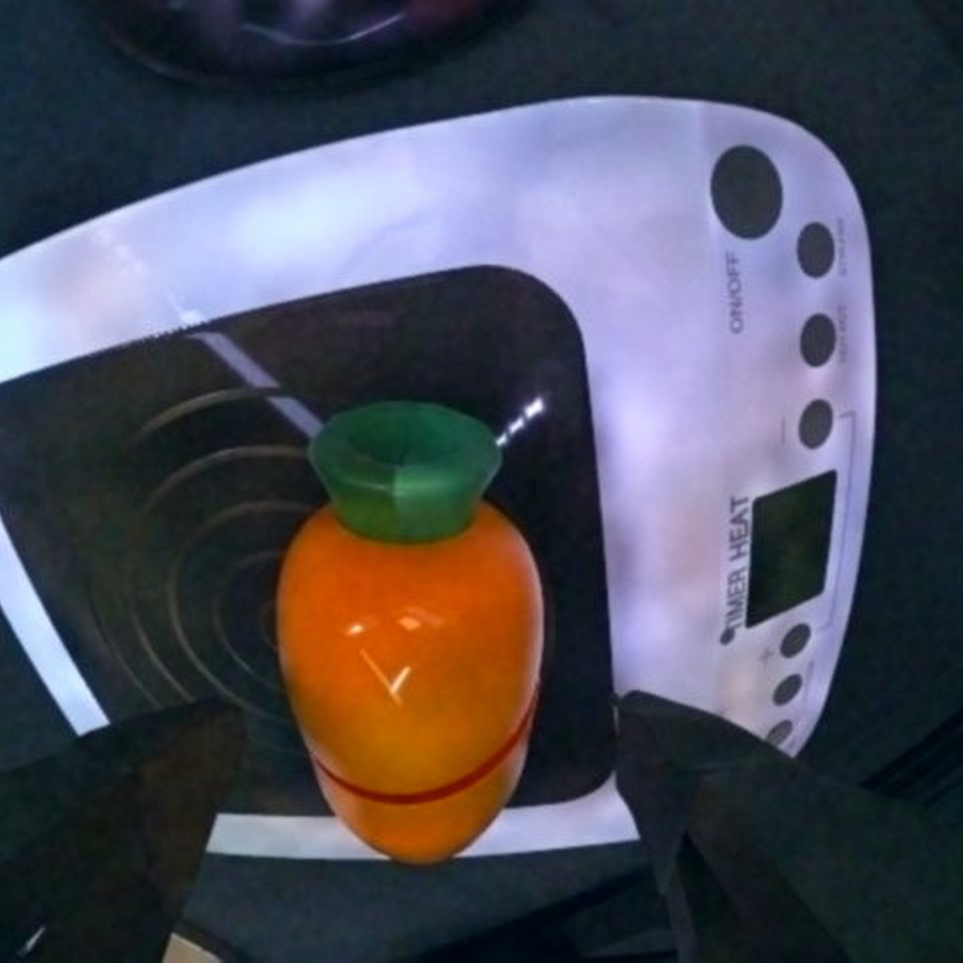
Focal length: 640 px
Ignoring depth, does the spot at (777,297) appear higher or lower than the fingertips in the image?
higher

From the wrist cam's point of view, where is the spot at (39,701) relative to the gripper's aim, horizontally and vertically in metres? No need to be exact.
0.14 meters left; 0.07 meters down

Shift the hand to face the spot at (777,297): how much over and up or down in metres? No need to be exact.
0.05 meters right; 0.06 meters up

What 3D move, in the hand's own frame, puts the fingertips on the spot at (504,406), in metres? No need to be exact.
0.01 meters right; 0.04 meters up; 0.02 meters forward

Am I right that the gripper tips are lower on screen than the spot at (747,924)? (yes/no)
no

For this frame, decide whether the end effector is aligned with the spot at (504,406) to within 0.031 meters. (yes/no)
no

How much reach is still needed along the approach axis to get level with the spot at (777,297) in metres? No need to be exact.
0.02 meters

